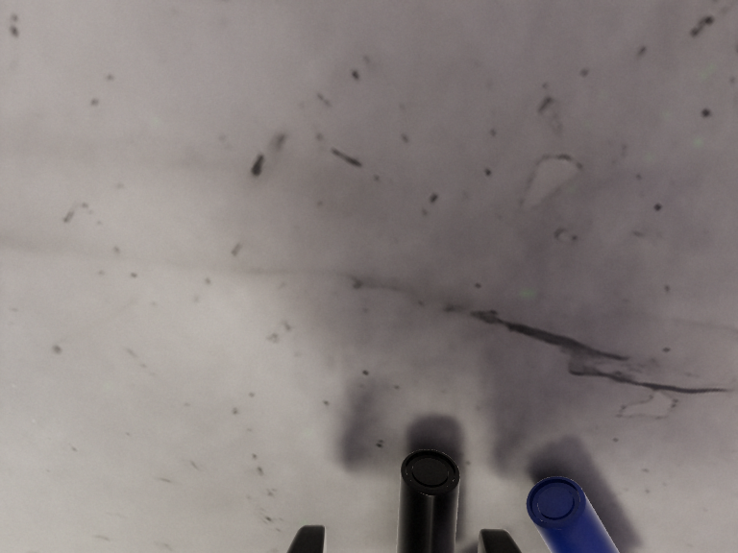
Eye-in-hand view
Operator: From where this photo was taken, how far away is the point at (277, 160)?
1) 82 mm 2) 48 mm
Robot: 1)
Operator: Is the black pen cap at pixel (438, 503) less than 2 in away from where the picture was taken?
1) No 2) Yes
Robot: 1)
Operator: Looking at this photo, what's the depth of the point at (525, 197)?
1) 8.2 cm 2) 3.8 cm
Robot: 1)
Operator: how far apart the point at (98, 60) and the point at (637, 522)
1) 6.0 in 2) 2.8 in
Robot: 1)
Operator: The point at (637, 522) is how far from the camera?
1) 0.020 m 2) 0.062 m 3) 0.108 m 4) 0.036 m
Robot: 3)
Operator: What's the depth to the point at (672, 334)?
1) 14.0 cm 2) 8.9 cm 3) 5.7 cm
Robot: 2)
